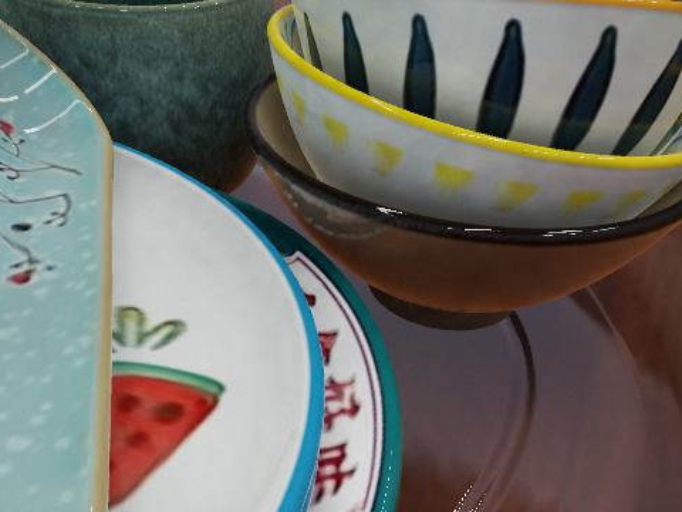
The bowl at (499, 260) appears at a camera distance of 16.5 cm.
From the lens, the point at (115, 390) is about 14.4 cm away.
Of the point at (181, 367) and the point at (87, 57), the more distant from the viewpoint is the point at (87, 57).
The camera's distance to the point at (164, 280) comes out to 17.6 cm.
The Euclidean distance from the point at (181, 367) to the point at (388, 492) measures 5.2 cm.
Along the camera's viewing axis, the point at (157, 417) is 13.9 cm out.
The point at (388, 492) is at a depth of 12.5 cm.
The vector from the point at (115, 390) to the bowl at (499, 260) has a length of 8.6 cm.
